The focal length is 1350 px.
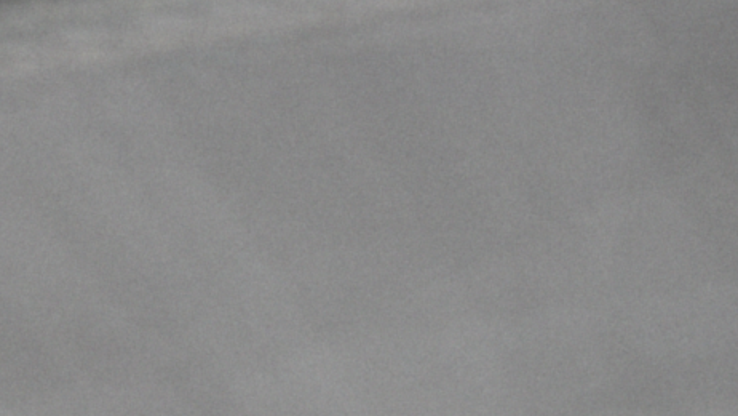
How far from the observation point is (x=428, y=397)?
0.041m

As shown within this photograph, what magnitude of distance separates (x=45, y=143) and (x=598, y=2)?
0.051ft

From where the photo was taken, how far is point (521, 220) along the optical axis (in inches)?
1.53

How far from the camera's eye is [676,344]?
4.1cm

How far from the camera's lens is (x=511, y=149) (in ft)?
0.125

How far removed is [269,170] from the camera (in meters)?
0.038

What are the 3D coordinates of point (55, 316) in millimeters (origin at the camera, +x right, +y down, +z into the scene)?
(-9, 3, 40)

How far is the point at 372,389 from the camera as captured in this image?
1.62 inches

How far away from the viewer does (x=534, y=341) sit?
41 millimetres

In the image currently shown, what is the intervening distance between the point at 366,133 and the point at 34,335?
12 millimetres

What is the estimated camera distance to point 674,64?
1.46 inches

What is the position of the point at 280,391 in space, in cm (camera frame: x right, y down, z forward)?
(-0.3, 0.6, 4.1)

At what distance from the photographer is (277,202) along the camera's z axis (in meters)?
0.039

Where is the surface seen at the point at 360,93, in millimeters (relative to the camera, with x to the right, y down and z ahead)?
(0, -3, 37)
